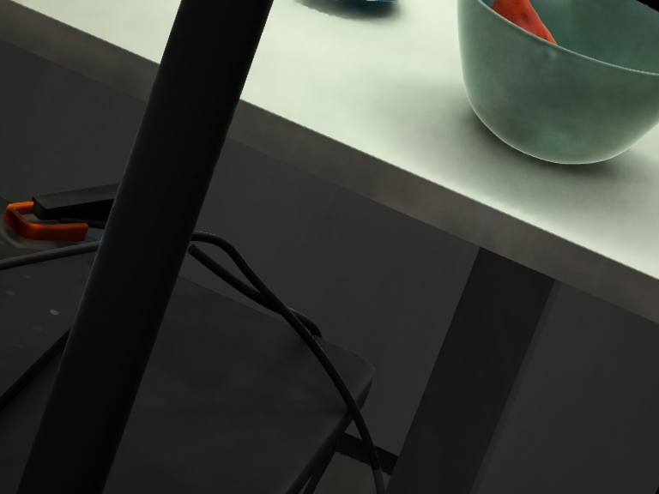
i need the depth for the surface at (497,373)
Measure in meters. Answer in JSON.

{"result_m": 2.38}

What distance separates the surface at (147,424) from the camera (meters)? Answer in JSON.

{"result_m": 1.62}

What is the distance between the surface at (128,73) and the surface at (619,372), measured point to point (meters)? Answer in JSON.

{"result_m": 1.31}

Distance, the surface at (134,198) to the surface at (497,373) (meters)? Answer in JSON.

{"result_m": 1.09}

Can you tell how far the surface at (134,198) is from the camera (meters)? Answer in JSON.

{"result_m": 1.32}

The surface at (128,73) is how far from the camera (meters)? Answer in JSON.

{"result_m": 1.93}

